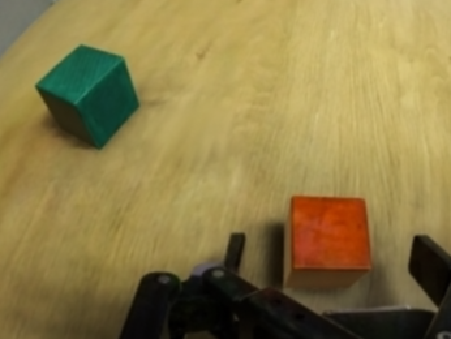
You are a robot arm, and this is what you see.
[request] From fingertips to the green cube at (x=102, y=108), what's the distance, in centimetres? Number only.
[reply] 16.9
[request] From fingertips to the surface at (x=181, y=231), what's the distance, in centimetres? Number only.
[reply] 8.7
[request] From fingertips to the surface at (x=442, y=16), what's the distance, in centimetres? Number only.
[reply] 36.6
[request] From fingertips to the surface at (x=344, y=171), what's the distance, in centimetres? Number only.
[reply] 6.7
